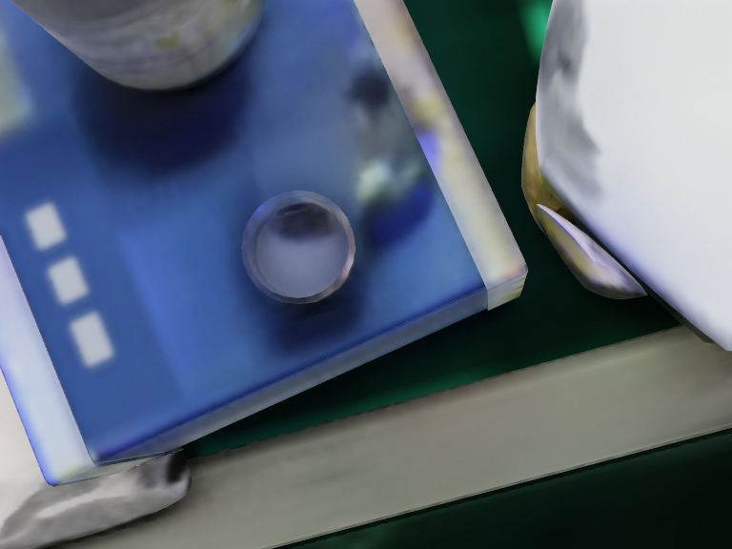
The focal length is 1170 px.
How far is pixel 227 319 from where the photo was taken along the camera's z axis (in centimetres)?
40.8

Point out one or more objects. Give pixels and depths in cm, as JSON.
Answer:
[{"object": "small round container", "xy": [315, 238], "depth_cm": 40.5}]

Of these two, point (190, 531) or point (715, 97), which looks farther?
point (190, 531)

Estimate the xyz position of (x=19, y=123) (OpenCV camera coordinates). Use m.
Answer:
(-0.125, -0.055, 0.424)

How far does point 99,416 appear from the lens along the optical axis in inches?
16.13

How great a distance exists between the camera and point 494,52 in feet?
1.72

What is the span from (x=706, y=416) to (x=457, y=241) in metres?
0.17

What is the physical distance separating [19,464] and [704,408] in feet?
0.94

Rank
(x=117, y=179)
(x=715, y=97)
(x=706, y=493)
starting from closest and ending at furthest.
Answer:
(x=117, y=179)
(x=715, y=97)
(x=706, y=493)

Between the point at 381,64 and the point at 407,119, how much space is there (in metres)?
0.02

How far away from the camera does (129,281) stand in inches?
16.28

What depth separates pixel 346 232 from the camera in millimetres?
396

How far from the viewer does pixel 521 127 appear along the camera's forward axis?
1.704ft

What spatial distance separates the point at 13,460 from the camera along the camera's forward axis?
47.5 centimetres

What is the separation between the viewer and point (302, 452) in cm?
51.4

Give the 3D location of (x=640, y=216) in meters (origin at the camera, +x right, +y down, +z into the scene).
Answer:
(0.108, -0.023, 0.461)

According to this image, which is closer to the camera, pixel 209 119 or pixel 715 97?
pixel 209 119

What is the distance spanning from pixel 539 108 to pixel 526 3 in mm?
77
